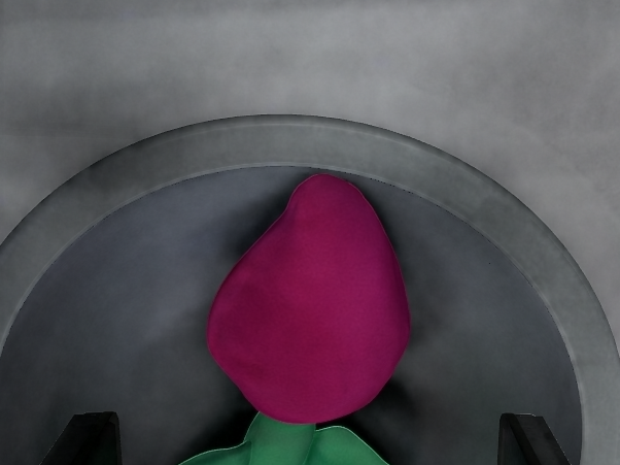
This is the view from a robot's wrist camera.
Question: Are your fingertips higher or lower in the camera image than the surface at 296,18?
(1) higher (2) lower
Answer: 2

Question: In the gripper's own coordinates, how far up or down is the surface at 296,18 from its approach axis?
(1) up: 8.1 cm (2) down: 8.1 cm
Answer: 1

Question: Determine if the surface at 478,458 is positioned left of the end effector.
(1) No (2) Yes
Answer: 1

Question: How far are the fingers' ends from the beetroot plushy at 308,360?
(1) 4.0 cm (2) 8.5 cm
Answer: 1

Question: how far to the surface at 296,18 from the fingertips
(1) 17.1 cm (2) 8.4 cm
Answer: 2

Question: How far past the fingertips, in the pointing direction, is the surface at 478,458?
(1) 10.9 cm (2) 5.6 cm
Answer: 2

